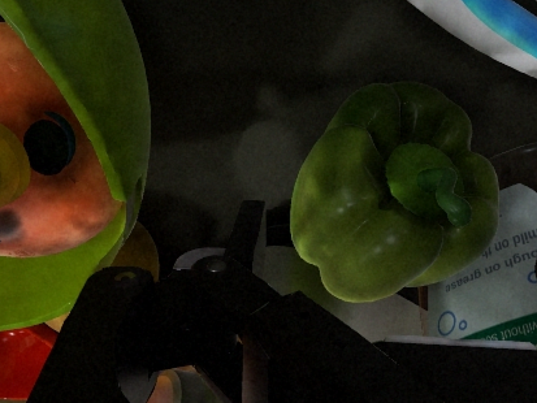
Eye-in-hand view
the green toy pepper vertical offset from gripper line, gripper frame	17 millimeters up
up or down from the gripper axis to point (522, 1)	up
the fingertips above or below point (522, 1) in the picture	below
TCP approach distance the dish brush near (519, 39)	18 millimeters
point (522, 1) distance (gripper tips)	91 millimeters
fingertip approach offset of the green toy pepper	16 millimeters
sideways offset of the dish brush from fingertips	40 millimeters to the right
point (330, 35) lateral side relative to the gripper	left
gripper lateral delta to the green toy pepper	5 millimeters to the left
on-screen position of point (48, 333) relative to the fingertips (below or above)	below
